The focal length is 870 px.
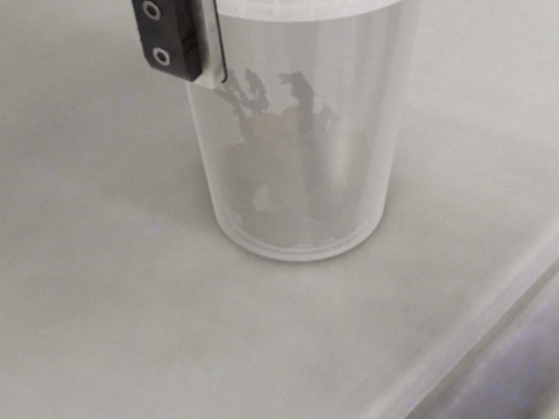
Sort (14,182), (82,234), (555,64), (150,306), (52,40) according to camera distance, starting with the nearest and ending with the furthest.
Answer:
(150,306) < (82,234) < (14,182) < (555,64) < (52,40)

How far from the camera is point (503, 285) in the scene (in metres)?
0.340

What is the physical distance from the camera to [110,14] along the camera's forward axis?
1.595 feet

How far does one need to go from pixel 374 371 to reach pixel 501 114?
0.531 ft

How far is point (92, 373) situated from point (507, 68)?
256 millimetres

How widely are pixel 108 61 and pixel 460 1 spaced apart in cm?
19.6

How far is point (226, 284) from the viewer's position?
34.1 cm

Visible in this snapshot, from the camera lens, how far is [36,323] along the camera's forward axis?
33.0 cm

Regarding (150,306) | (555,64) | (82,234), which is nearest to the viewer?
(150,306)

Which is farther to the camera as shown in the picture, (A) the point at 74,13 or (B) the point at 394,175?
(A) the point at 74,13

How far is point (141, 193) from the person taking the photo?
380 millimetres

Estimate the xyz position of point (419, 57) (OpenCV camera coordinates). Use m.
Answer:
(0.072, -0.078, 0.448)

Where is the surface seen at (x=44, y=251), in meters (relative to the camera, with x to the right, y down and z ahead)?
(-0.095, 0.017, 0.357)

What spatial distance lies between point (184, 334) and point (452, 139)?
0.158 m

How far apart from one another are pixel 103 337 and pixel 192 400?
0.147 feet

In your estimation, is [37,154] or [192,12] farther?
[37,154]

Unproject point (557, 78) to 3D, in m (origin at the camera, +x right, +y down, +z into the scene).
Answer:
(0.139, -0.065, 0.432)

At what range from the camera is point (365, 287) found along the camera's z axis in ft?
1.106

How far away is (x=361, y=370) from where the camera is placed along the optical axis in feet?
1.016

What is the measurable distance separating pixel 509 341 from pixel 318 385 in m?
0.131

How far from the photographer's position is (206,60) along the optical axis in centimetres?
24.3

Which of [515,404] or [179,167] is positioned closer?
[179,167]

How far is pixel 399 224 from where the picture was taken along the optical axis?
36.1 cm
